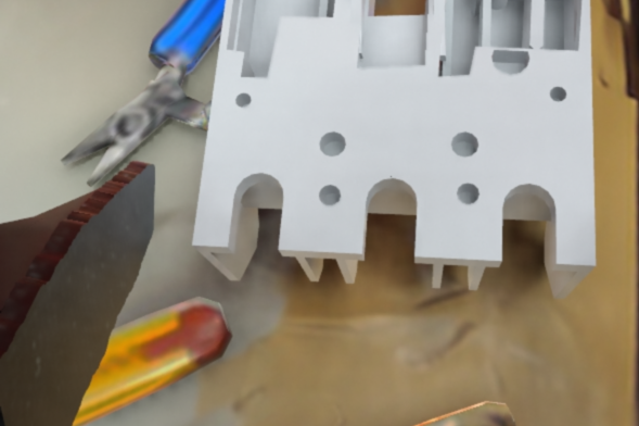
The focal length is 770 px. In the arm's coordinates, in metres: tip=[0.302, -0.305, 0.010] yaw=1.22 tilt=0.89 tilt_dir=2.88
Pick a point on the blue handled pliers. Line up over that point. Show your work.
Blue handled pliers: at (178, 33)
Going straight down, the gripper lands at: (421, 282)
Error right in the picture ≈ -0.066 m
Error up in the picture ≈ 0.070 m
Picture right, in the arm's axes = (cos(yaw), sin(yaw)) = (cos(1.22), sin(1.22)) = (0.344, 0.939)
Picture up, in the arm's axes = (-sin(yaw), cos(yaw)) = (-0.939, 0.344)
Move = error right × picture right + error up × picture up = -0.066 × (0.344, 0.939) + 0.070 × (-0.939, 0.344) = (-0.088, -0.038) m
Goal = tip + move = (0.302, -0.305) + (-0.088, -0.038) = (0.214, -0.343) m
Distance to move = √((-0.088)² + (-0.038)²) = 0.096 m
Lined up already (within 0.02 m)? 0.096 ≥ 0.02, so no
